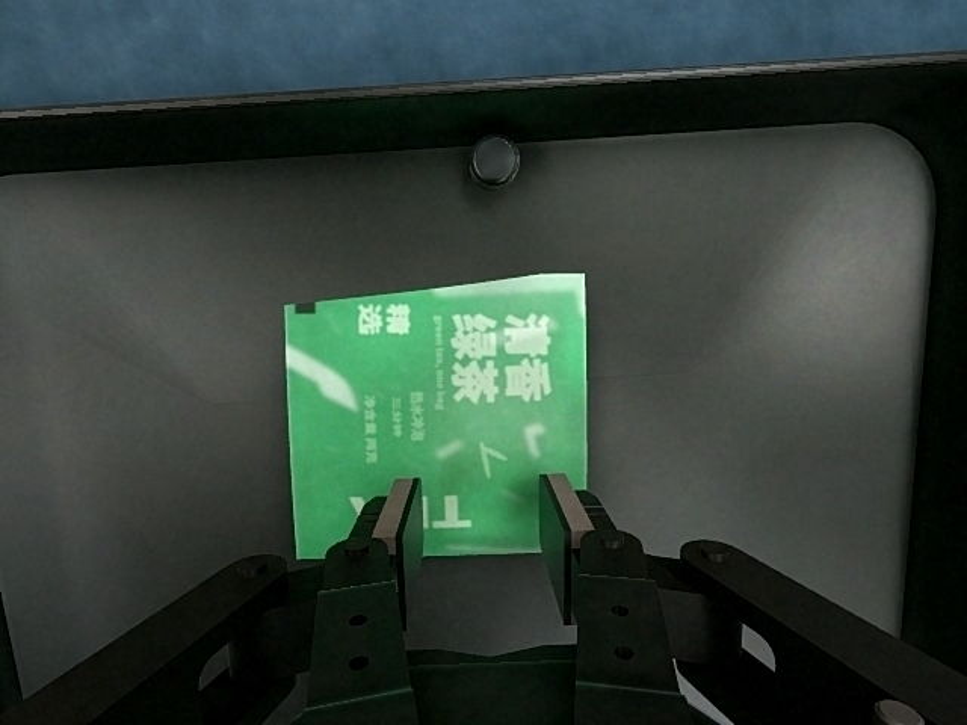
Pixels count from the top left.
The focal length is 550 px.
Point 304,508 is positioned to the gripper's left.
Point 129,618 lies to the gripper's left.
In the photo, point 878,287 is found to the right of the gripper.
Depth-wise, along the approach, point 878,287 lies in front of the fingers by 21 millimeters.
Measured from the camera, point 304,508 is 170 millimeters away.
